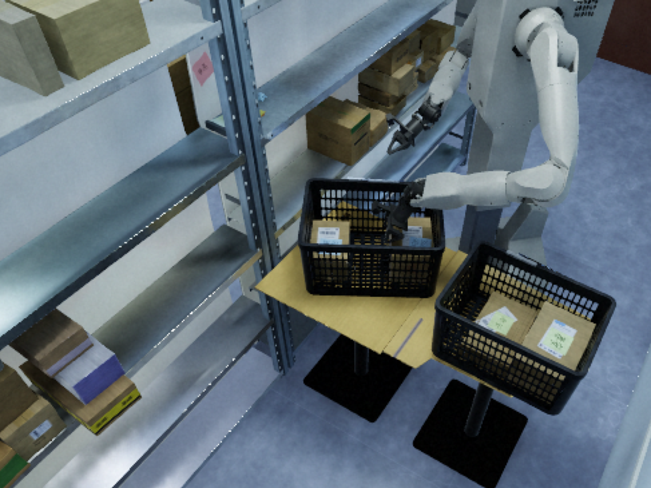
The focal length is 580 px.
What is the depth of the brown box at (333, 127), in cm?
228.6
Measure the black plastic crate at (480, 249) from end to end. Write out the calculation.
Actual size ≈ 47.9 cm
Edge pixels: (443, 287), (591, 361)
Size in pixels = sqrt((591 - 443)^2 + (361 - 287)^2) = 165 px
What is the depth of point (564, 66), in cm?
174.7
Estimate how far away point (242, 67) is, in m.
1.549
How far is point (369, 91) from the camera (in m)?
2.523
